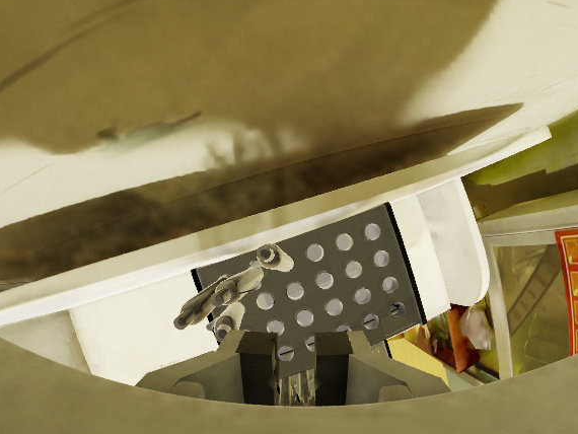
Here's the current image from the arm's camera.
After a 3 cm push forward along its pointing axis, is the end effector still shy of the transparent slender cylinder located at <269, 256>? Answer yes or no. no
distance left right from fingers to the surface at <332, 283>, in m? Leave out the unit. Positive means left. -0.020
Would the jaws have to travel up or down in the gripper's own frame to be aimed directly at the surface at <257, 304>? down
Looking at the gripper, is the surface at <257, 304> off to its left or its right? left
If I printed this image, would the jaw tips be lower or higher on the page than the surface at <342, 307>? lower
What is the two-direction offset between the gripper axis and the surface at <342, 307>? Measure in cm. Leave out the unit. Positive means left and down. (-2.7, 2.2)
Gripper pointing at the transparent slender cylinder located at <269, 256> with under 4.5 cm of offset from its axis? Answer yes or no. yes
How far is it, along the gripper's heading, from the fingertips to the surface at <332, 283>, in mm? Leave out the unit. 103
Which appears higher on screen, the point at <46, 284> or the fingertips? the point at <46, 284>
